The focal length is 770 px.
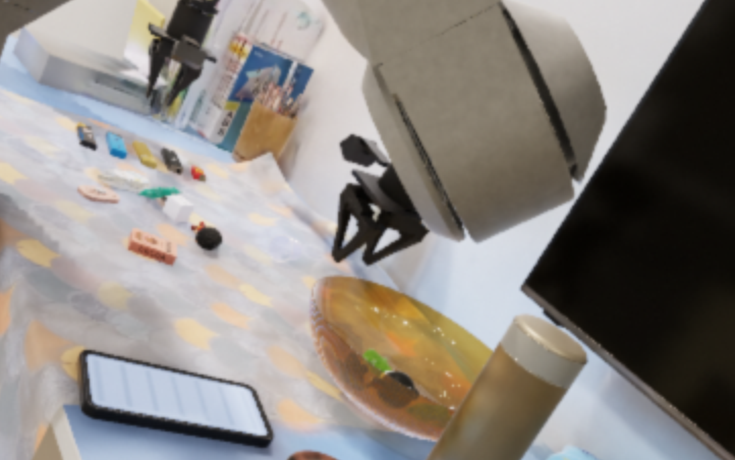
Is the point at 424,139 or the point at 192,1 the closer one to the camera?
the point at 424,139

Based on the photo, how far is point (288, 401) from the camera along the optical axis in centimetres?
73.5

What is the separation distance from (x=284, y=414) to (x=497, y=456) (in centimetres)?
20.3

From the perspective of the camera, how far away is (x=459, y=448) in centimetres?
64.6

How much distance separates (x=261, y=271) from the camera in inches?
39.89

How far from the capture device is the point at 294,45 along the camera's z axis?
60.07 inches

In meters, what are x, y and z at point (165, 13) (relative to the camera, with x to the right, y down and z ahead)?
(-0.379, -0.407, 1.449)

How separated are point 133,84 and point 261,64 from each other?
0.240 m

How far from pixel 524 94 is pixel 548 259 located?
1.897 ft

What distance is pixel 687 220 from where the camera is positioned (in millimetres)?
779

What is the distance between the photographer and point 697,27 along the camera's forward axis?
0.824 m

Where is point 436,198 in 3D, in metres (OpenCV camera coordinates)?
(0.032, -0.015, 0.361)

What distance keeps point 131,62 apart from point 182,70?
0.415 m

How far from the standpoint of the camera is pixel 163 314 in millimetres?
767

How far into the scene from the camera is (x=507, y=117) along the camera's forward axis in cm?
34.2

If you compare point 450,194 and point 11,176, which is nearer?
point 450,194
